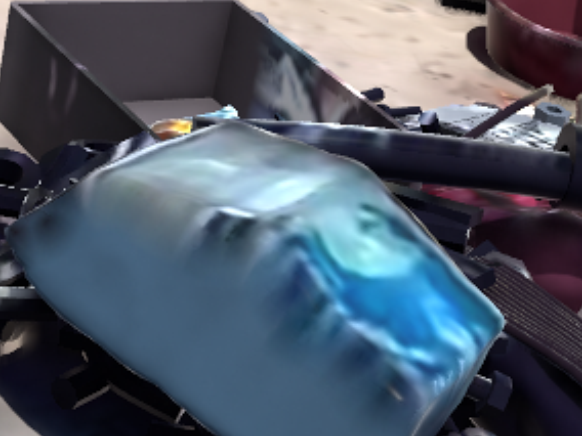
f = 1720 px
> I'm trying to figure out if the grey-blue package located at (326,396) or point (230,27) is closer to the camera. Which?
grey-blue package located at (326,396)
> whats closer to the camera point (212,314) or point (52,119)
point (212,314)
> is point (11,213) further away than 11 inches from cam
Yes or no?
yes
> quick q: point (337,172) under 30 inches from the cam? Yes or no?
yes
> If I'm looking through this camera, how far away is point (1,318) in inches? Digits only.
21.6
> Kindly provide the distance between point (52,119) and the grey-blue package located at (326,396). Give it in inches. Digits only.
10.6
